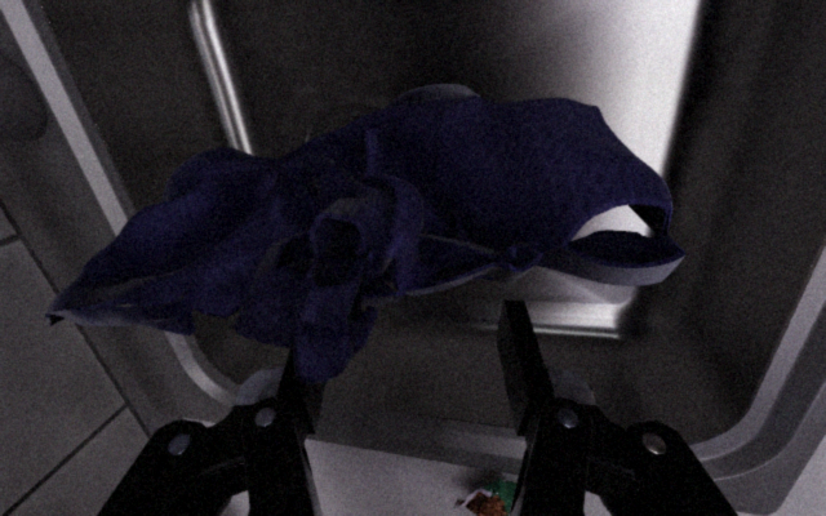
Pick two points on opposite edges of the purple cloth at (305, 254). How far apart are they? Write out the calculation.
Real span ≈ 20.0 cm
Opposite edges: (72, 323), (639, 156)
Apparent span = √((639 - 72)² + (323 - 156)²) = 591 px
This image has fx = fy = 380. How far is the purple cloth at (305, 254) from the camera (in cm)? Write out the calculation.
Depth = focal length · real span / apparent span = 380 · 20.0 / 591 = 12.9 cm
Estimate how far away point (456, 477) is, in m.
0.341
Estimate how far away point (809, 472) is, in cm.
24.6
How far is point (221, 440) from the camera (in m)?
0.093
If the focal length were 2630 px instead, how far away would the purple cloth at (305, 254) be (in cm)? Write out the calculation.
Depth = focal length · real span / apparent span = 2630 · 20.0 / 591 = 89.0 cm
